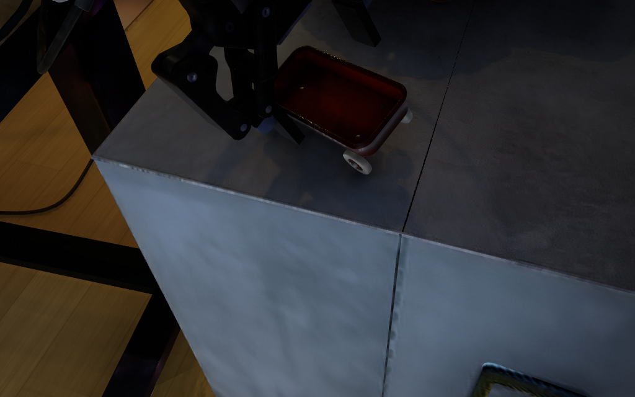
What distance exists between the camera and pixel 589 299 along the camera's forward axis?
31.7cm

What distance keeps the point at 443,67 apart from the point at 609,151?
0.446 ft

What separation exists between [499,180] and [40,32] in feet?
0.96

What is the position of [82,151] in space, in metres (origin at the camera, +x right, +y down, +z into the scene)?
(-0.638, -0.129, 1.492)

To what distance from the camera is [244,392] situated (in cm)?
67.7

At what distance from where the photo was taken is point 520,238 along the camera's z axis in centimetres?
32.4

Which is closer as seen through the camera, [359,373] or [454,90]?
[454,90]

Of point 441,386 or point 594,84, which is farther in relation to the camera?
point 441,386

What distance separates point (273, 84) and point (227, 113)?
0.03 meters

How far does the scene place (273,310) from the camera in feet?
1.55

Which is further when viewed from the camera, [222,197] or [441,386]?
[441,386]

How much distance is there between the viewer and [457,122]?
0.39m

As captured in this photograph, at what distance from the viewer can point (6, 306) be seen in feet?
3.89

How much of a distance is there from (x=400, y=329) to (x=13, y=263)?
0.99m

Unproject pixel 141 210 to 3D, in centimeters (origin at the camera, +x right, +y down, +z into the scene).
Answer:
(-13.5, 0.9, 42.0)

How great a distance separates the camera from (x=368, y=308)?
0.41m

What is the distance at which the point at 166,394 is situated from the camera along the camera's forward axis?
1.04 meters
